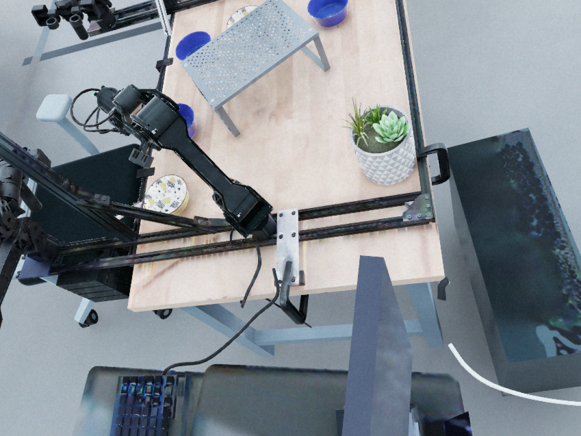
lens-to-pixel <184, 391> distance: 0.98 m
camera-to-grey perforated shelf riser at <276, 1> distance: 1.34 m
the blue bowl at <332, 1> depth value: 1.45 m
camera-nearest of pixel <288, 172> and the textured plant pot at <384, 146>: the textured plant pot at <384, 146>
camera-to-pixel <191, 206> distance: 1.29 m
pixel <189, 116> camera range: 1.40 m
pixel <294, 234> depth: 1.13 m
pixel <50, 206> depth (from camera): 1.95 m
